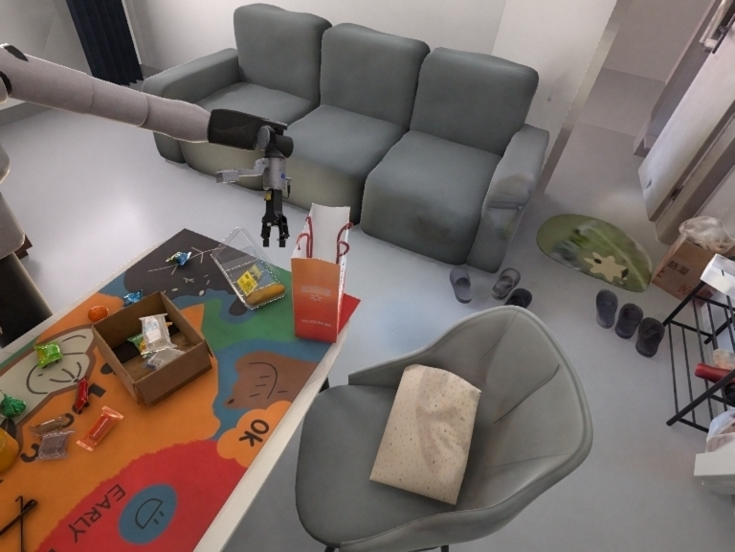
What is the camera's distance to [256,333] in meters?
0.997

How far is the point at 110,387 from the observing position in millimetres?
864

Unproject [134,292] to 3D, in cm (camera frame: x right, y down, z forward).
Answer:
(-59.3, 4.3, 105.3)

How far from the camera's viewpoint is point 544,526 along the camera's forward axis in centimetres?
141.7

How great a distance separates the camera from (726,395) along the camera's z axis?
4.999 ft

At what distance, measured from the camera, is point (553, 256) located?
2458 millimetres

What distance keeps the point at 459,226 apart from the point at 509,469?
1.406m

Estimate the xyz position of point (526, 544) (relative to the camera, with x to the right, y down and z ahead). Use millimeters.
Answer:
(529, 890, 1373)

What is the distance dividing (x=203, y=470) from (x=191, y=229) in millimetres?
1828

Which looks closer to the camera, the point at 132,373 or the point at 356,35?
the point at 132,373

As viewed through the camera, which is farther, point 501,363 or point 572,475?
point 572,475

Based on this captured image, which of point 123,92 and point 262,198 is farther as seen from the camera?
point 262,198

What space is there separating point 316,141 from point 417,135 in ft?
2.106

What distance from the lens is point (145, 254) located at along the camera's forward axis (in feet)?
3.803

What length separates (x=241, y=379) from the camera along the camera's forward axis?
90.6 cm

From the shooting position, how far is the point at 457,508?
998 mm

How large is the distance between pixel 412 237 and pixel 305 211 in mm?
718
